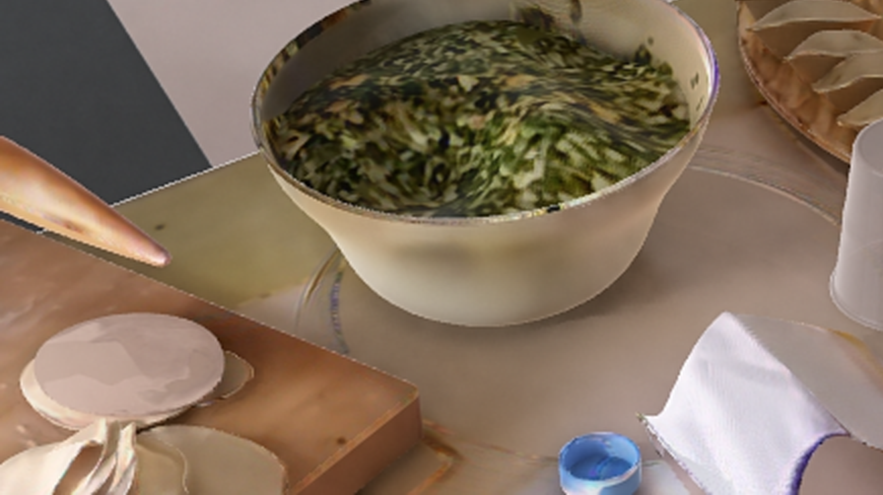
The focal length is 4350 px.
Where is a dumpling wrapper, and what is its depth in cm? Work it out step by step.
Pixel: (70, 368)
Edges: (35, 365), (225, 365)
Size in the image = 225 − 35 = 190 px
Physical size ≈ 8.1 cm
Depth = focal length × physical size / size in the image = 4350 × 8.1 / 190 = 185.4 cm
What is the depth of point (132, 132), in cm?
246.5
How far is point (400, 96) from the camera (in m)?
1.911
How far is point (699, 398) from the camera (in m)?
1.772
